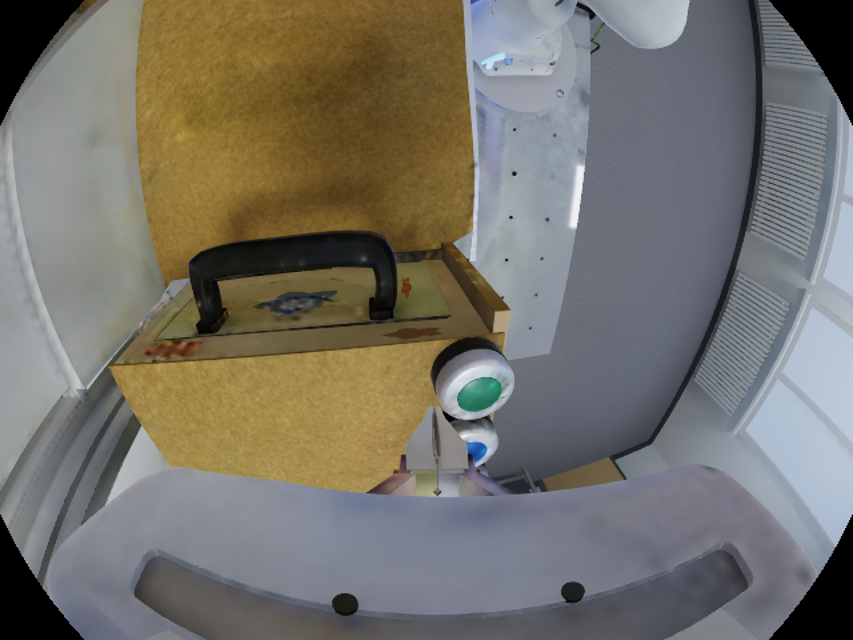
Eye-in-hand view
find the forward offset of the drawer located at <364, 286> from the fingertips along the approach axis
211 mm
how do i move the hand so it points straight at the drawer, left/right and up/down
left 78 mm / up 73 mm
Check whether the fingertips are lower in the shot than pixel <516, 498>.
no
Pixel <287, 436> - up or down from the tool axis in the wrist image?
down
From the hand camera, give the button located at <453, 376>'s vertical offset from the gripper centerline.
up 4 mm
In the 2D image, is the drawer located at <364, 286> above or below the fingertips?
above
